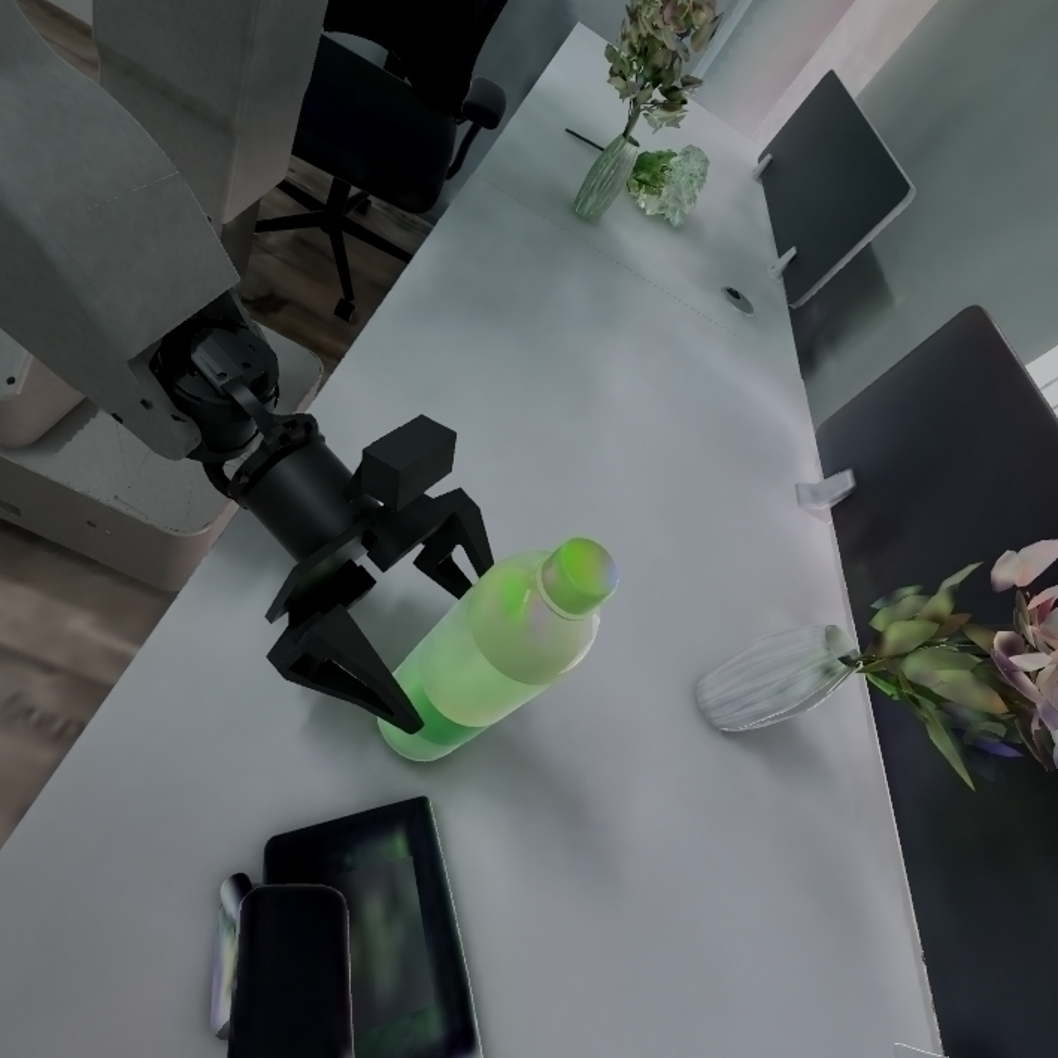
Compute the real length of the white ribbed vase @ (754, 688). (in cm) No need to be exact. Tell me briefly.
around 13 centimetres
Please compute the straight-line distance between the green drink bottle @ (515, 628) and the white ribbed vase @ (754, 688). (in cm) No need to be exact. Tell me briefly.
Straight line: 29 centimetres.
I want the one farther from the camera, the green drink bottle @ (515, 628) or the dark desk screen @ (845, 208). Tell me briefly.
I'd go with the dark desk screen.
